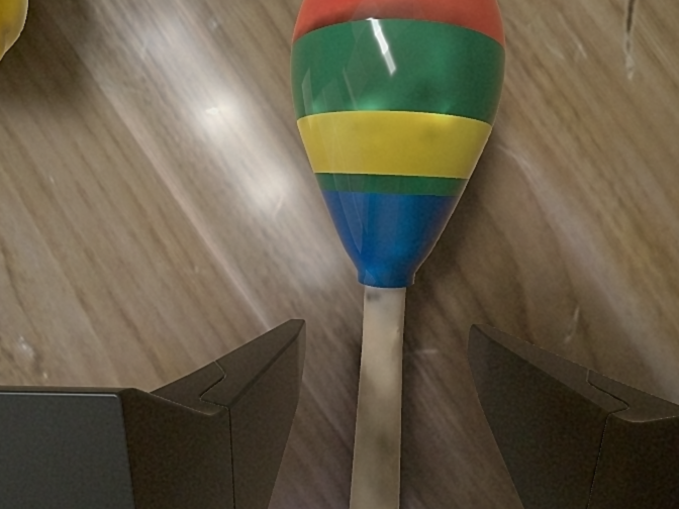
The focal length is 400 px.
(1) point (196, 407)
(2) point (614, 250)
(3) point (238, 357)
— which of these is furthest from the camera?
(2) point (614, 250)

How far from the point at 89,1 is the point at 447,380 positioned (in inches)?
7.20

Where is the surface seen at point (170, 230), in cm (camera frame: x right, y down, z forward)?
(-5.9, -0.9, 14.4)

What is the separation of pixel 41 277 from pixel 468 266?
0.495 ft

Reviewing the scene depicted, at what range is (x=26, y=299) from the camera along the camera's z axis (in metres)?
0.148

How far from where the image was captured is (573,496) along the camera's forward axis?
63mm

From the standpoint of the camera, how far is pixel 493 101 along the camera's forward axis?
0.092 meters

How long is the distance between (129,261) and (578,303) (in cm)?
16.0

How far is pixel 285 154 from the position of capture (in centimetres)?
14.0

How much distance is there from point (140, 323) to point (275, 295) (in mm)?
49

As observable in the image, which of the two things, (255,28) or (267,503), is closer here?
(267,503)

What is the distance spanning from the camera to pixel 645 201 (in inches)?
5.25

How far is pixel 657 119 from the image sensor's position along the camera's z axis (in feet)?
0.433

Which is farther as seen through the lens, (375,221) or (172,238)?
(172,238)

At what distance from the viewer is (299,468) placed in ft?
0.476

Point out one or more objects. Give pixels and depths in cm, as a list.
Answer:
- multicoloured maraca (385,4): 7.9 cm

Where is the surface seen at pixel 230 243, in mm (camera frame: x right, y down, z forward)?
(-38, -4, 143)

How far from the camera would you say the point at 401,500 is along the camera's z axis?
5.65 inches
